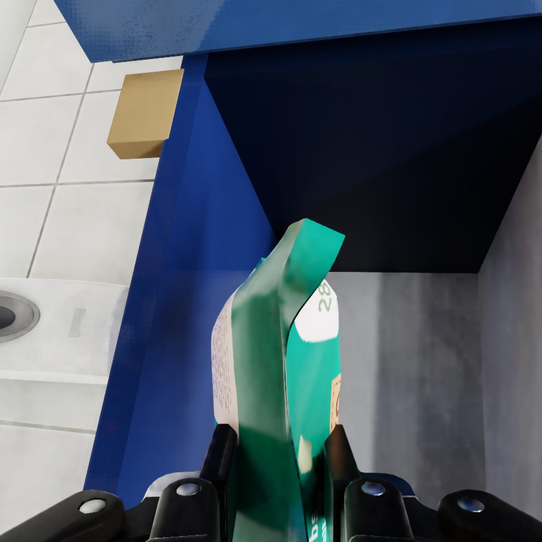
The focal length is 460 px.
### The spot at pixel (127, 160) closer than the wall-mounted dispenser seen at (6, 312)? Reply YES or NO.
NO

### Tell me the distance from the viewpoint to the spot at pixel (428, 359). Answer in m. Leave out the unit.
0.534

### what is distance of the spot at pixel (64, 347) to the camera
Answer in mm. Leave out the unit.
573

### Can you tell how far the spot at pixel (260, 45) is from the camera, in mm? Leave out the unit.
327

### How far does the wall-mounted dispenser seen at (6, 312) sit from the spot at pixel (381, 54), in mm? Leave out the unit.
539

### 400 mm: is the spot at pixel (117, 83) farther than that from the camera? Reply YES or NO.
YES

